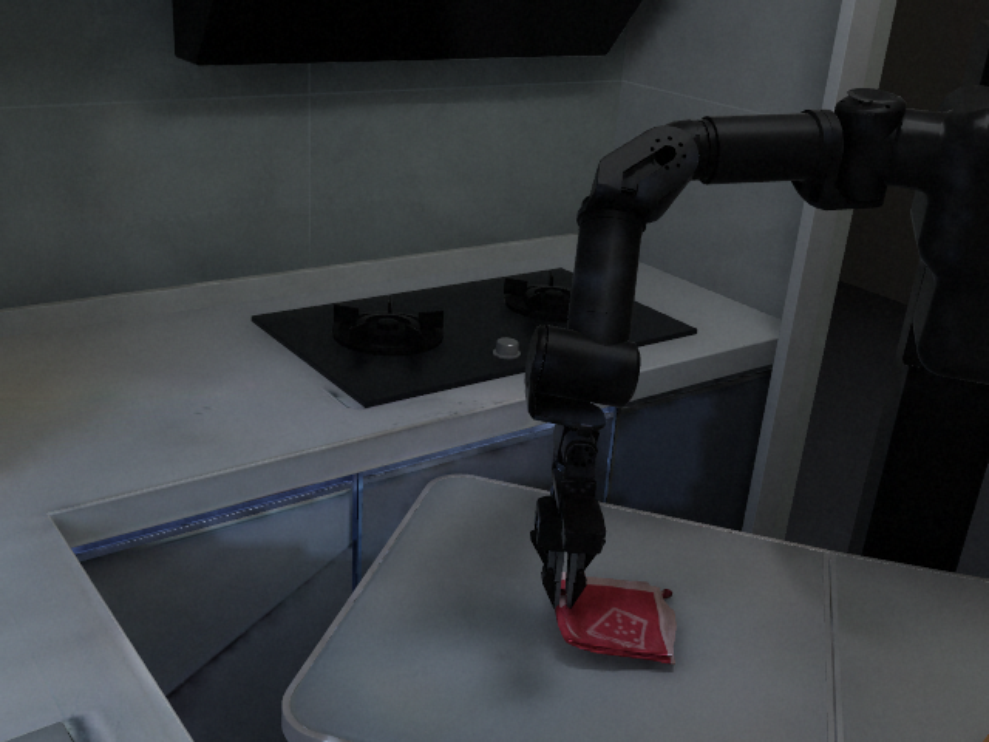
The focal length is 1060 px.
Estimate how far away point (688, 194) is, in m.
2.283
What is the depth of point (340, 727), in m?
1.145
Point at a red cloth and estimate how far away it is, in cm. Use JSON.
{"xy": [600, 628], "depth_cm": 130.3}
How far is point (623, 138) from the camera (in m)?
2.411
